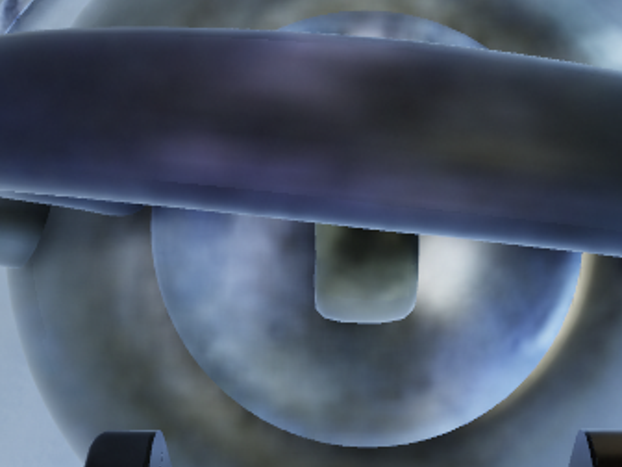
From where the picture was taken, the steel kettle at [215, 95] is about 7.6 centimetres away.
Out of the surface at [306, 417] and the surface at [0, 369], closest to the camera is the surface at [306, 417].
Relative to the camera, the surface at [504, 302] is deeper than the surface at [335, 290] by 2.6 centimetres.
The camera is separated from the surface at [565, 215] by 7.4 centimetres.
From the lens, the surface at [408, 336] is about 16.8 centimetres away.
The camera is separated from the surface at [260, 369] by 17.3 centimetres.
